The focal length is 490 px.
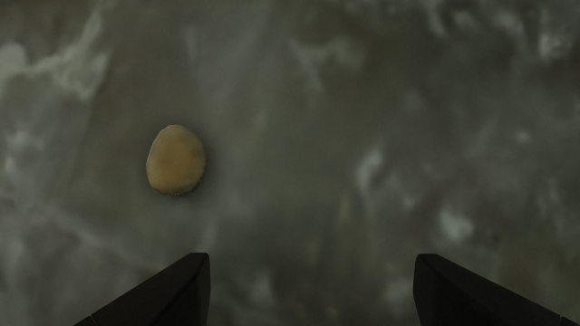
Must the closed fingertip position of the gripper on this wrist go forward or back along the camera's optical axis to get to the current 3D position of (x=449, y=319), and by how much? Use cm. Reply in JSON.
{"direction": "back", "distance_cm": 2.0}

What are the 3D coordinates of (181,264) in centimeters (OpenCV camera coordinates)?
(-2.1, 2.0, 9.6)

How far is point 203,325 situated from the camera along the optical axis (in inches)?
3.86

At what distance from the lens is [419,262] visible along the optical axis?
10.4cm

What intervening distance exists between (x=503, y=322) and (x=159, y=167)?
155 mm

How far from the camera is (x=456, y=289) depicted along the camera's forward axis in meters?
0.09

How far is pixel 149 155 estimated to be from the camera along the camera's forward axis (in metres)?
0.20

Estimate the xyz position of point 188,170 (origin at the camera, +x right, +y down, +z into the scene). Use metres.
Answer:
(-0.042, 0.003, 0.200)

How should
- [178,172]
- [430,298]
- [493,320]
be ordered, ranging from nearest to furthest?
[493,320]
[430,298]
[178,172]

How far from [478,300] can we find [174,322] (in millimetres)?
50

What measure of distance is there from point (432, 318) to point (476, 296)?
16mm

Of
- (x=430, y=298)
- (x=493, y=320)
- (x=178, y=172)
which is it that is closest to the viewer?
(x=493, y=320)

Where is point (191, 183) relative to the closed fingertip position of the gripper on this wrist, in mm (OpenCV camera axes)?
(-45, -17, 92)

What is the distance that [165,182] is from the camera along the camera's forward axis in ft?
0.65

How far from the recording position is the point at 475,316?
79mm

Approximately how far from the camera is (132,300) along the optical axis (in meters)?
0.08

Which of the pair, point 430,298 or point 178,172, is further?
point 178,172

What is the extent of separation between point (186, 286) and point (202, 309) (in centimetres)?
1.4

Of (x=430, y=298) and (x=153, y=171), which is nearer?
(x=430, y=298)

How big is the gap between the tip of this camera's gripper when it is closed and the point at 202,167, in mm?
105

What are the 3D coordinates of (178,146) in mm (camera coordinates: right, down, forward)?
(-46, -7, 201)

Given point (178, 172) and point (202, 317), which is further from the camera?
point (178, 172)

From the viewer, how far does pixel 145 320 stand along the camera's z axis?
0.234 ft

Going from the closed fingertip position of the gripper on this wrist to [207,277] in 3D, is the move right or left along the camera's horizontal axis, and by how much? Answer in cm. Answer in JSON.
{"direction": "left", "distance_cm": 2.2}

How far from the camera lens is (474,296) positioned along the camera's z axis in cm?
8.1

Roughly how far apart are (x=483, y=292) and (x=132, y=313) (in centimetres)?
5.7
